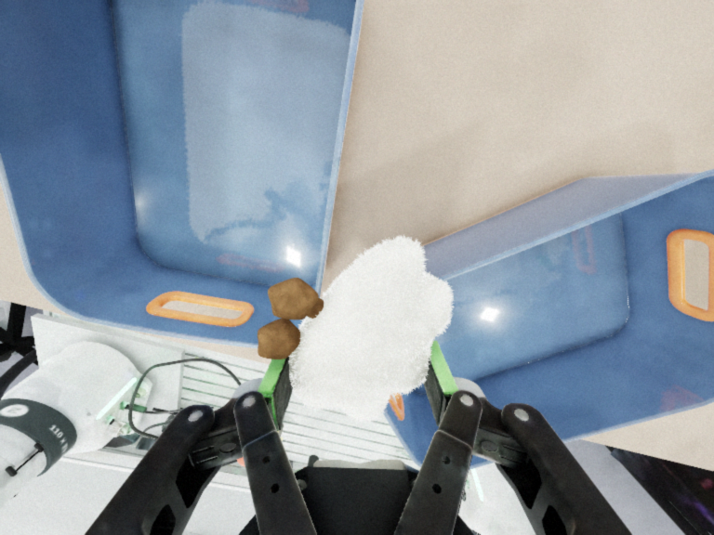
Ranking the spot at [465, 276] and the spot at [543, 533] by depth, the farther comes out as the spot at [465, 276].
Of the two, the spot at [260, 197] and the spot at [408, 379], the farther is the spot at [260, 197].
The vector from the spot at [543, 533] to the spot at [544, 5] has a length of 32.3 centimetres.
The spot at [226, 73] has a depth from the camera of 20.4 centimetres.
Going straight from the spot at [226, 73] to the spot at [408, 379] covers 25.9 centimetres.
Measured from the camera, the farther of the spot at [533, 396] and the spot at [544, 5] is the spot at [533, 396].
